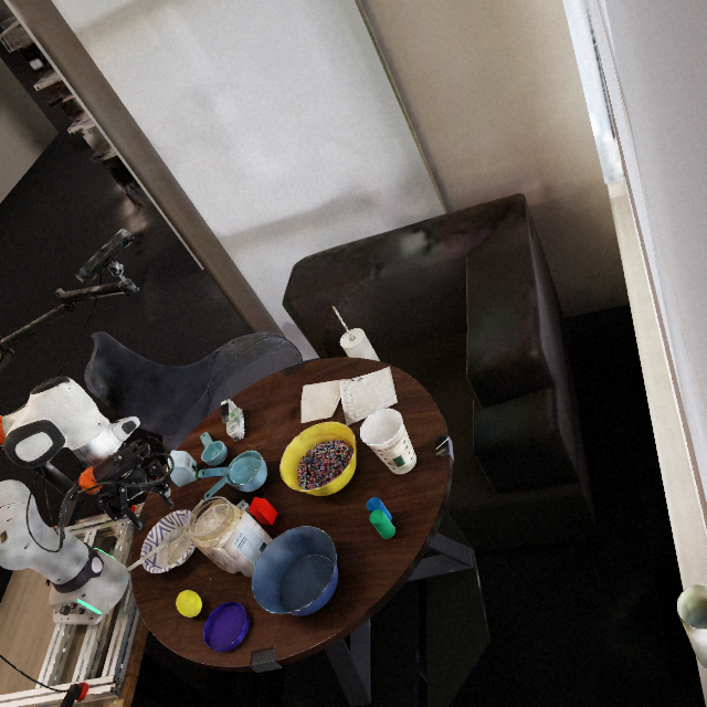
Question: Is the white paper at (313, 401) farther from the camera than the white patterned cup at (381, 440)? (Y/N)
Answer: Y.

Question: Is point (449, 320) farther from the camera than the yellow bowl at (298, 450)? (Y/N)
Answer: Y.

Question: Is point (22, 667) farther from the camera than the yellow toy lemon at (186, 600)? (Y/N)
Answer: Y.

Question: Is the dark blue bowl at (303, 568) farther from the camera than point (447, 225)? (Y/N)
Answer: N.

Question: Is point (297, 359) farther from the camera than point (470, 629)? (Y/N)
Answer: Y.

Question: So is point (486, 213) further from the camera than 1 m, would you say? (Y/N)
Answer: Y.

